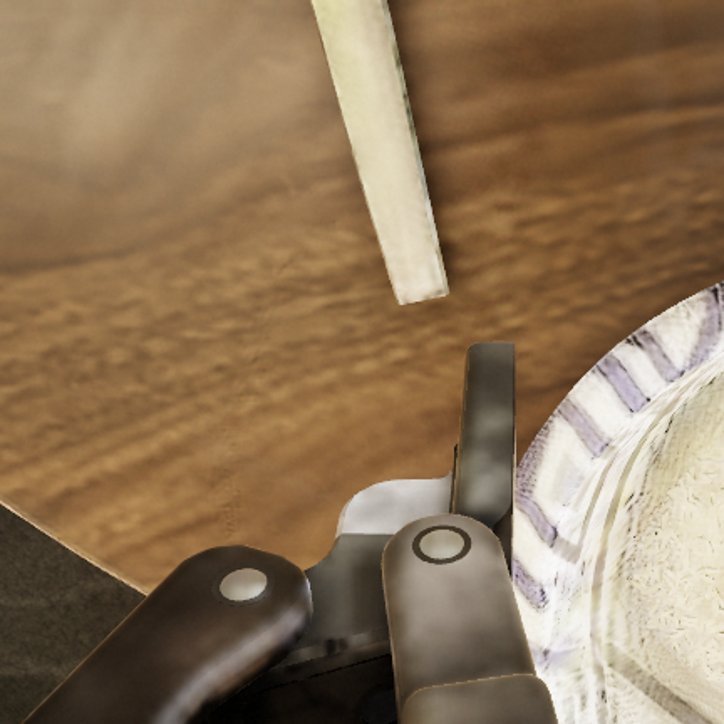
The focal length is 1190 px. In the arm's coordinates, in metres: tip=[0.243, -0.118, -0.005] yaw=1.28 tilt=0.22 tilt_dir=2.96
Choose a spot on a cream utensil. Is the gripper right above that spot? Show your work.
Cream utensil: pixel (369, 91)
Where the gripper would land: (594, 251)
Offset right in the image: about -0.044 m
Offset up in the image: about 0.032 m
Image right, in the arm's axes = (cos(yaw), sin(yaw)) = (cos(1.28), sin(1.28)) = (0.287, 0.958)
Image up, in the arm's axes = (-sin(yaw), cos(yaw)) = (-0.958, 0.287)
Move = offset right * image right + offset up * image up = -0.044 * (0.287, 0.958) + 0.032 * (-0.958, 0.287) = (-0.043, -0.033) m
New position = tip + move = (0.243, -0.118) + (-0.043, -0.033) = (0.200, -0.151) m
Distance to move = sqrt((-0.043)^2 + (-0.033)^2) = 0.054 m
Lined up (within 0.02 m)? 0.054 >= 0.02, so no
